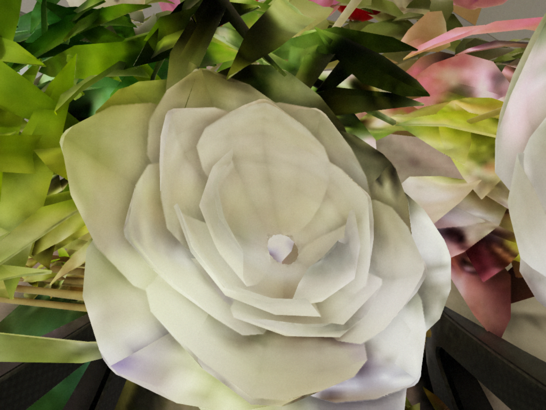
From the camera, how far is the point at 170,80 (meters)? Reply in plain English.
About 0.024 m from the camera.
From the camera, how far is the point at 451,255 (meters)? Reply in plain English.
About 0.076 m from the camera.
From the camera, how far is the point at 299,302 (meters)? Reply in plain English.
About 0.017 m from the camera.
From the camera, how far is the point at 451,381 (meters)? Reply in plain English.
About 0.081 m from the camera.
From the camera, how far is the point at 50,236 (meters)? Reply in plain English.
About 0.067 m from the camera.
From the camera, how far is the point at 362,16 (meters)? Reply in plain English.
About 0.248 m from the camera.
